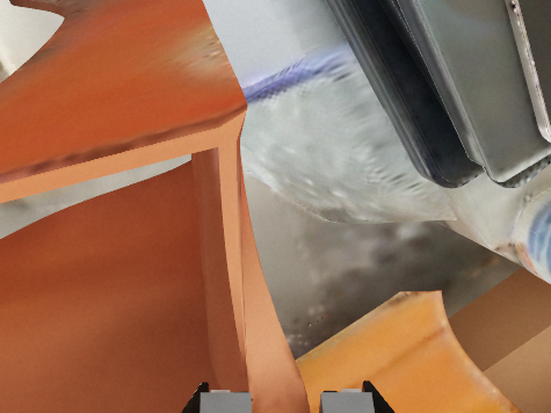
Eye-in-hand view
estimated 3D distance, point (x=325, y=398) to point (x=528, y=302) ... 59.8 cm
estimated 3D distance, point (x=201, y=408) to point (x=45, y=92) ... 7.0 cm
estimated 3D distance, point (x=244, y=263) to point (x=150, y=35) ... 7.1 cm
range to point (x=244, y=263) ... 13.7 cm
